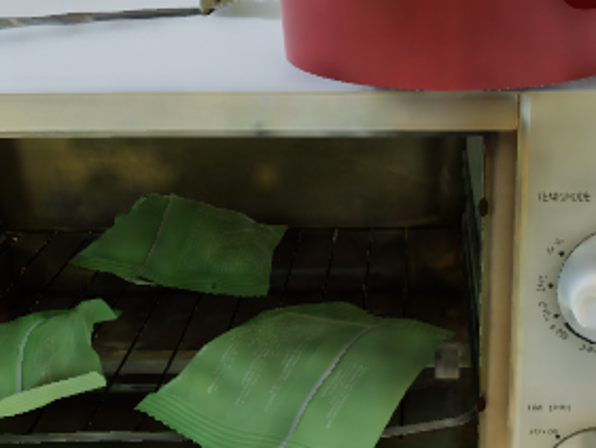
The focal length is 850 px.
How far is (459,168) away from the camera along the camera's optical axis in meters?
0.462

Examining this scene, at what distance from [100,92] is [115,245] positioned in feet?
0.466

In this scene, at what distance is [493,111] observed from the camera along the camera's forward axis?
0.249 meters

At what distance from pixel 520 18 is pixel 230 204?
10.94 inches

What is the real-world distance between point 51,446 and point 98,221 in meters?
0.152

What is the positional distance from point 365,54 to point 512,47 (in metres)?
0.042

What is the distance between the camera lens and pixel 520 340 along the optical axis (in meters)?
0.269

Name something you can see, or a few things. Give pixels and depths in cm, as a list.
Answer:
- green packet (308, 410): 30.4 cm

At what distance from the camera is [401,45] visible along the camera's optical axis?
24.1 centimetres

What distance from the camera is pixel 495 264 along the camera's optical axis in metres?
0.274

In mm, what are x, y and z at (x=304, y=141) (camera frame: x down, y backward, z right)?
(-45, -468, 5)

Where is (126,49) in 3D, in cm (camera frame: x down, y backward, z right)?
(-6.1, -31.3, -5.9)

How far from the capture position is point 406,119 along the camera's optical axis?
25.3 centimetres

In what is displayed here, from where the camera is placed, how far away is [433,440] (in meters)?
0.366

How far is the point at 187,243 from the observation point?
405mm
